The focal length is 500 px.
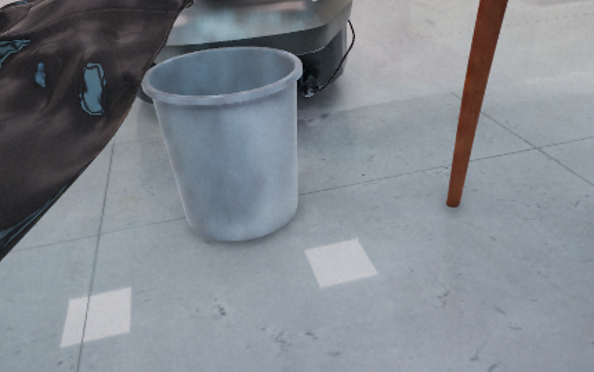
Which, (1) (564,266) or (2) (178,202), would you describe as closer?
(1) (564,266)

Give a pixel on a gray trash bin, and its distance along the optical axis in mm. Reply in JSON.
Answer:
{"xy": [214, 103], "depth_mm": 625}

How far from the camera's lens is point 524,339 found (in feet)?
1.86

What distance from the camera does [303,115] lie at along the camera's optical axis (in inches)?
45.67

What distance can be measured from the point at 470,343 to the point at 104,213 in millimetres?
614

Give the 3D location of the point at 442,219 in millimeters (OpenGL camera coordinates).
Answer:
(225, -51, -774)

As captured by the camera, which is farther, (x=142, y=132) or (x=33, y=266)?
(x=142, y=132)

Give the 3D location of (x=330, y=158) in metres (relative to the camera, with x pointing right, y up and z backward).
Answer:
(0.066, 0.054, -0.971)

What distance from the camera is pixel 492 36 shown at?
642 millimetres

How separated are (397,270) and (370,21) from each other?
55.65 inches

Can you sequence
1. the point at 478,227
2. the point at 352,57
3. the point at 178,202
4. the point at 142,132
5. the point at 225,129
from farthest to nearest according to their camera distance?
the point at 352,57
the point at 142,132
the point at 178,202
the point at 478,227
the point at 225,129

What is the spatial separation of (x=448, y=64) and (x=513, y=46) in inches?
10.19

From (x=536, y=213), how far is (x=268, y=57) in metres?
0.48

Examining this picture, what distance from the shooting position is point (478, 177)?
34.25 inches

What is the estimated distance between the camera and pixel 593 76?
1236mm

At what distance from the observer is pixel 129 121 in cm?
120.8

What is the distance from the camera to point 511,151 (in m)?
0.94

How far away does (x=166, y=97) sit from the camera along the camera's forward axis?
63.9cm
